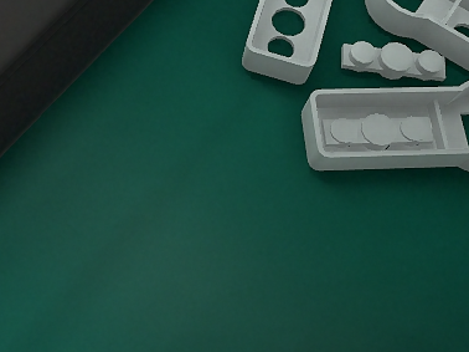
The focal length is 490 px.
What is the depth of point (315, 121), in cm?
11.2
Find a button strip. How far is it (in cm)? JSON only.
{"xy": [384, 64], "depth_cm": 12.3}
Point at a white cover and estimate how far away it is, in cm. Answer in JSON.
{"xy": [365, 125], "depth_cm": 11.7}
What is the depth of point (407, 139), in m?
0.117
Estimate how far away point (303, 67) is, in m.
0.118
